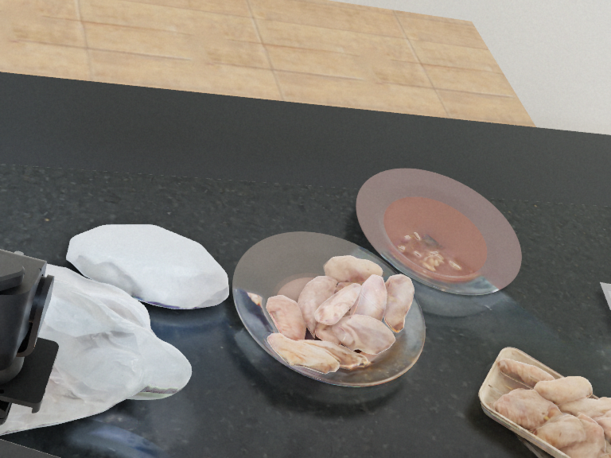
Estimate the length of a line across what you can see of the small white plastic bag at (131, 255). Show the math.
Actual span ≈ 17.9 cm
Opposite edges: (78, 234), (228, 296)
Apparent span = √((228 − 78)² + (296 − 234)²) = 162 px
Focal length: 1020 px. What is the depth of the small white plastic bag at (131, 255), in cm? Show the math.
Depth = focal length × actual span / apparent span = 1020 × 17.9 / 162 = 112.7 cm
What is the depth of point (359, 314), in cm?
117.9
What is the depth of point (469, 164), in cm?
152.4
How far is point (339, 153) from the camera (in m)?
1.440
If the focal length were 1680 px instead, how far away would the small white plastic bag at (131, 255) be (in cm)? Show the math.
Depth = focal length × actual span / apparent span = 1680 × 17.9 / 162 = 185.6 cm
